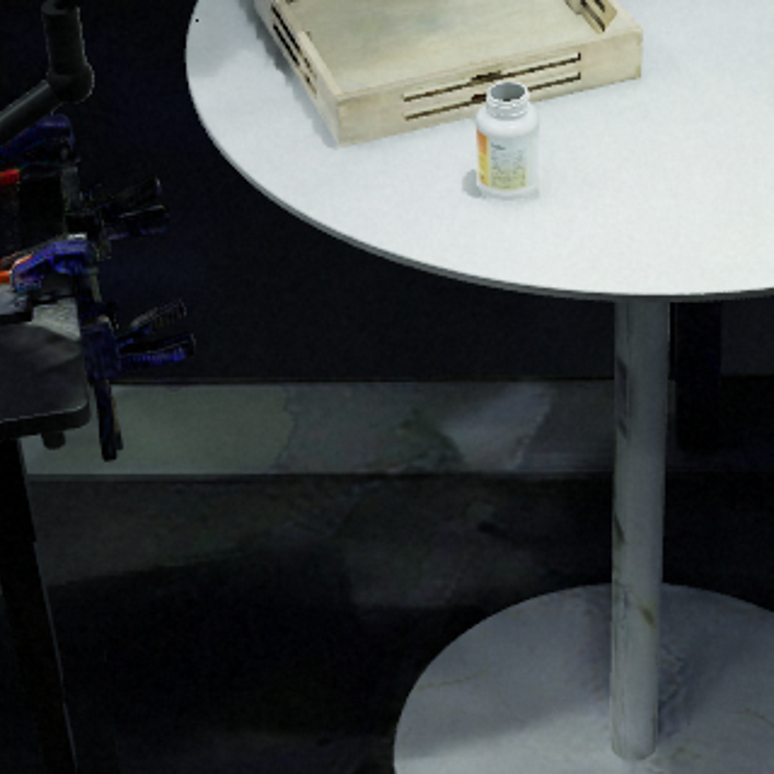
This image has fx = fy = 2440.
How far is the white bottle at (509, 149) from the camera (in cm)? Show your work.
Real size ≈ 10.5 cm
Edge pixels: (509, 82), (509, 200)
Size in the image = 200 - 82 = 118 px
Depth = focal length * real size / size in the image = 2440 * 10.5 / 118 = 217.1 cm
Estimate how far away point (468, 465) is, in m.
3.531
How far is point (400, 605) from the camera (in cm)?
334.0
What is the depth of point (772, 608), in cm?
324.0
